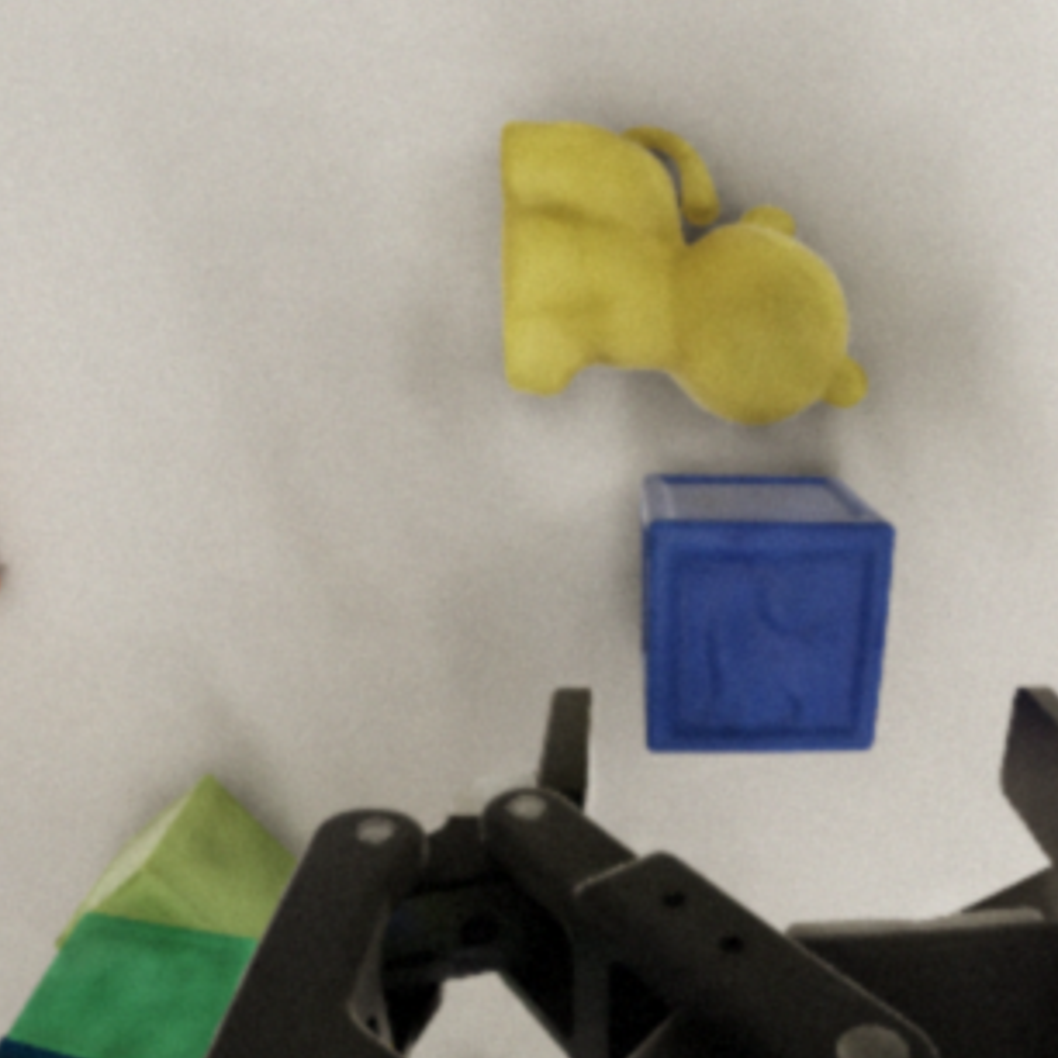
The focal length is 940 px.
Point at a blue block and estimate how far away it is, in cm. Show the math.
Location: (769, 665)
Edge pixels: (639, 613), (887, 613)
Apparent span = 887 - 639 = 248 px
Actual span: about 5.4 cm
Distance = focal length * actual span / apparent span = 940 * 5.4 / 248 = 20.5 cm
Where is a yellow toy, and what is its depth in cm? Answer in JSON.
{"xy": [603, 271], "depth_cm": 19.7}
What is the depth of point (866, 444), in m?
0.243
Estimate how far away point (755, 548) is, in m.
0.194
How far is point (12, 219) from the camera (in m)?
0.209
